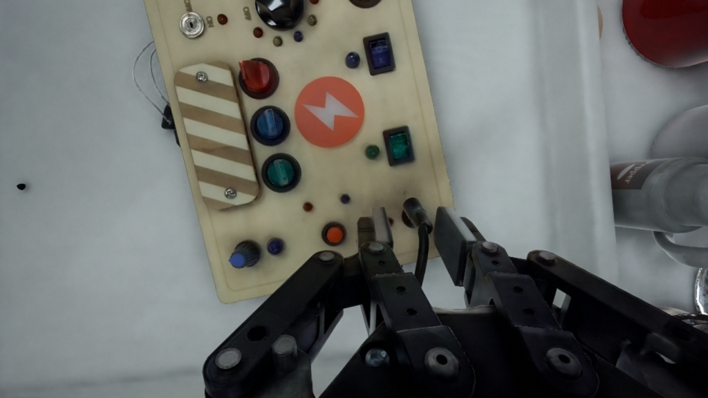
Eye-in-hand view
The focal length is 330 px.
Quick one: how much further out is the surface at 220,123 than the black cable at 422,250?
37mm
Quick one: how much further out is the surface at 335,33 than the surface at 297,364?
106mm
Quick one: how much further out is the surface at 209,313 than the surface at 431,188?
35mm
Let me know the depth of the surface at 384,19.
190mm
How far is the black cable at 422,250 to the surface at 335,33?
132mm
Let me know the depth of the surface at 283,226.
196mm
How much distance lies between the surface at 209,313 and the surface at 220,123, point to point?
132mm
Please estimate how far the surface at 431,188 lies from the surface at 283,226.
91mm
